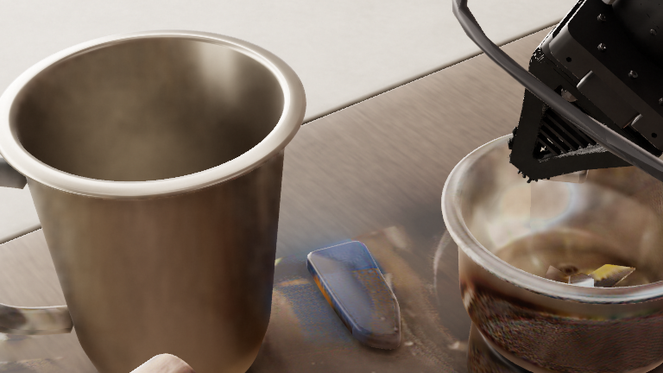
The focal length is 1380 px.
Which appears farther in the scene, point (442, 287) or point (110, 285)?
point (442, 287)

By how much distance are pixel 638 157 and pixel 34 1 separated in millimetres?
671

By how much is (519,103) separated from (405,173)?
11.1 centimetres

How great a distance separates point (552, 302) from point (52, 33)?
52.3 cm

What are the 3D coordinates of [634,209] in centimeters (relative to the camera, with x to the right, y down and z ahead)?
(15.5, 1.2, 70.4)

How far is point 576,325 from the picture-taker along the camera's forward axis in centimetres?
61.0

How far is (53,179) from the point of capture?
0.586m

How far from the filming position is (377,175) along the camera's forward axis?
2.775ft

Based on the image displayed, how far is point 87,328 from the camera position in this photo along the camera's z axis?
66.2 centimetres

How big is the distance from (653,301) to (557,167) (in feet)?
0.238

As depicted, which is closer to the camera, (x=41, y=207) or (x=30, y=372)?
(x=41, y=207)

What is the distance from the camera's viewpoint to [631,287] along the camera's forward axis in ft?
1.949

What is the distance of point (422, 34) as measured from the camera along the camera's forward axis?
3.252 feet

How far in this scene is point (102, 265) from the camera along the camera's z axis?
2.032ft

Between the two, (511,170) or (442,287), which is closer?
(511,170)

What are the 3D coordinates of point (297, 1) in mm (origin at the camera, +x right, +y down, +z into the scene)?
(-26, -139, 1036)

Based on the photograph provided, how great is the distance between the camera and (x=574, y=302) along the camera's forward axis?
602mm

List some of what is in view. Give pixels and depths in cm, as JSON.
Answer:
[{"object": "dark metallic mug", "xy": [152, 234], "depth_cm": 60.2}]
